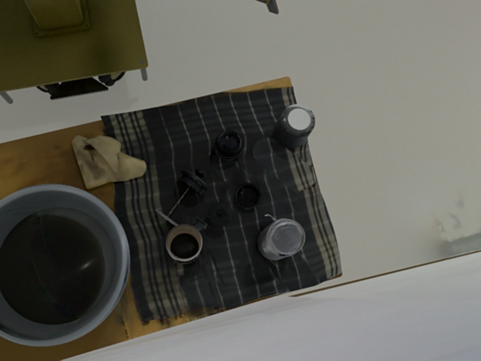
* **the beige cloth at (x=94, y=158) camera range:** 47 inches
